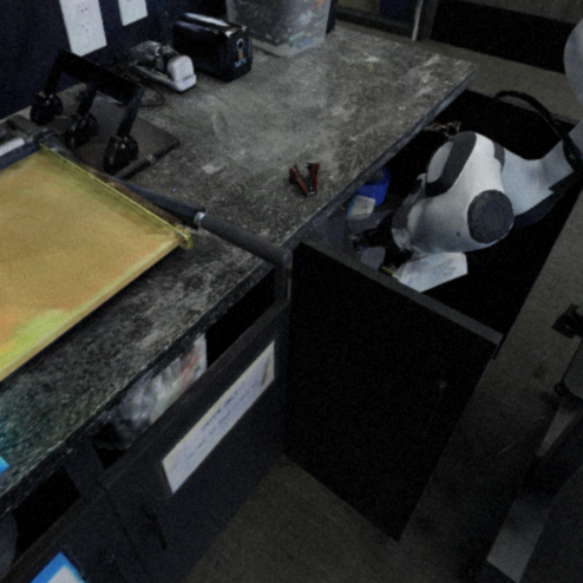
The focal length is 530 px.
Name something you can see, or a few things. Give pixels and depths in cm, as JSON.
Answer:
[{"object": "black desk accessory", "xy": [105, 125], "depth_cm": 89.5}]

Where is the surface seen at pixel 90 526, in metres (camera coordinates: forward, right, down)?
(0.708, -0.264, 0.303)

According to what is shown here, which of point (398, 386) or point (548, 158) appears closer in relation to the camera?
point (548, 158)

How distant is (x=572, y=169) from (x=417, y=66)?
0.492 meters

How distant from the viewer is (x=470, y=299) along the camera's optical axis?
4.883 feet

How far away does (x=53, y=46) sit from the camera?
946 mm

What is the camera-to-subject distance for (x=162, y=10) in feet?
3.662

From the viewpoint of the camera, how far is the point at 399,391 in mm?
892

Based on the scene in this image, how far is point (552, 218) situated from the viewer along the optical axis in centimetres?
119.3

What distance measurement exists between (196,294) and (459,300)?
1.015 m

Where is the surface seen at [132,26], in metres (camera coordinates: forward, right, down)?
(1.073, -0.347, -0.581)

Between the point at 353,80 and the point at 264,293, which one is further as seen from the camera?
the point at 353,80

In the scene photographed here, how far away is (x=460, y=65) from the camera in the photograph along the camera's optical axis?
111.5cm

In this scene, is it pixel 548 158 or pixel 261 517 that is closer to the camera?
pixel 548 158

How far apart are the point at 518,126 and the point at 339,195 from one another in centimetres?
51.4

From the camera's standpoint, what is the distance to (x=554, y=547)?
4.501 ft

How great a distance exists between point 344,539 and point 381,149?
3.043 ft

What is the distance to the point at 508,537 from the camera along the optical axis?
1.283 meters
